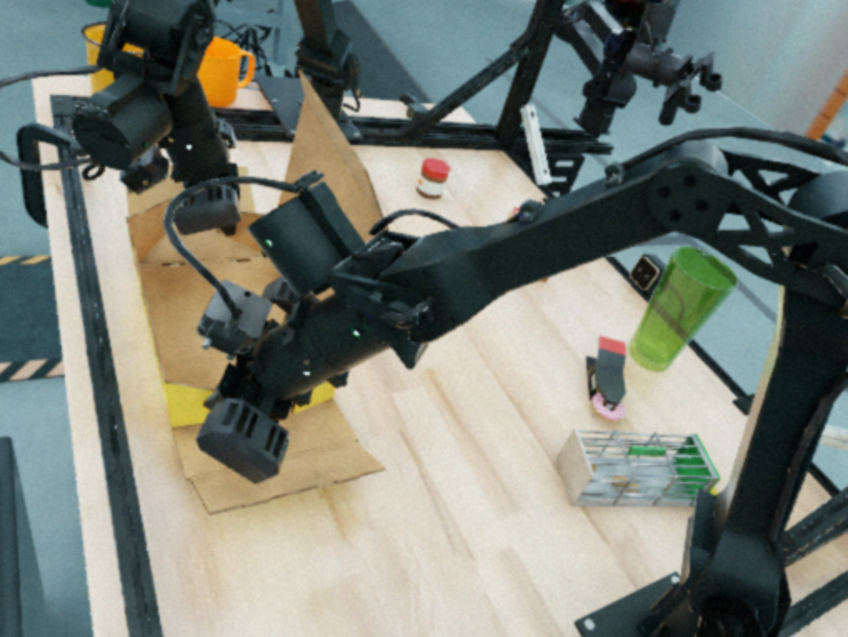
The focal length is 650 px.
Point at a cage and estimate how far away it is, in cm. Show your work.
Location: (692, 454)
Edge pixels: (558, 466), (714, 466)
Apparent size = 714 - 558 = 156 px
Real size ≈ 16.4 cm
Depth = focal length * real size / apparent size = 650 * 16.4 / 156 = 68.3 cm
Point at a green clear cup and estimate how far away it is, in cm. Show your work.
Location: (687, 285)
Edge pixels: (630, 356), (715, 256)
Apparent size = sqrt((715 - 630)^2 + (356 - 256)^2) = 131 px
Real size ≈ 17.1 cm
Depth = focal length * real size / apparent size = 650 * 17.1 / 131 = 84.8 cm
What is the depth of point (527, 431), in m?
0.718
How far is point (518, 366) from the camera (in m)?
0.797
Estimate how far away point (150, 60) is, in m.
0.612
